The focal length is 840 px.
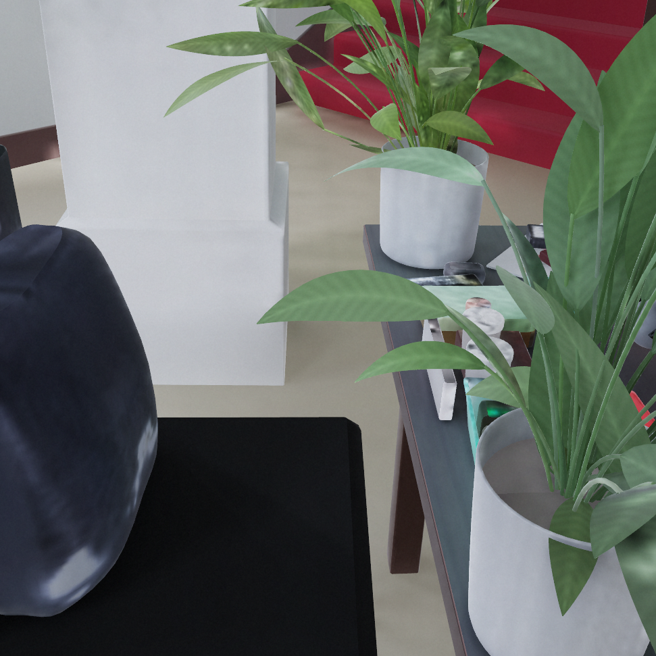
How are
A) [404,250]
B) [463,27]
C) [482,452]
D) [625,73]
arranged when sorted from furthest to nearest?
[404,250]
[463,27]
[482,452]
[625,73]

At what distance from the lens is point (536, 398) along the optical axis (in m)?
0.630

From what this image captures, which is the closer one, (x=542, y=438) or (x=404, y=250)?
(x=542, y=438)

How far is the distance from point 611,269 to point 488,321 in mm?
394

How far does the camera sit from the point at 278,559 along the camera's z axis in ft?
3.515

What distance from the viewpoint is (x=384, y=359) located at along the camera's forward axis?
0.656 meters

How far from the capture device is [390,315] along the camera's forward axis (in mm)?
598

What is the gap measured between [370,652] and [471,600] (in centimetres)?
34.4

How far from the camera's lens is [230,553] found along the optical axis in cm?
108.0

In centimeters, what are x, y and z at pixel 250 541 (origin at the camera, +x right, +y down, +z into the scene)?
(-9.9, 27.4, 109.7)

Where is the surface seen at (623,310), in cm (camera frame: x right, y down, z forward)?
(18.9, -1.1, 53.3)

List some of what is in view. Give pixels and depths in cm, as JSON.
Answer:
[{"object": "long thin rectangular bar", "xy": [438, 379], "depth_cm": 93.3}, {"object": "potted plant", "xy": [446, 105], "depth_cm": 117.6}]

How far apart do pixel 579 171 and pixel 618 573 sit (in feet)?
0.872

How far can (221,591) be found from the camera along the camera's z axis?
102.9 cm

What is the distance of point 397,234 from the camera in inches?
48.68

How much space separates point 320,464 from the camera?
122.4 cm

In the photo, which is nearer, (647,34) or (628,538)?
(628,538)

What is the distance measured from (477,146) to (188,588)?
741mm
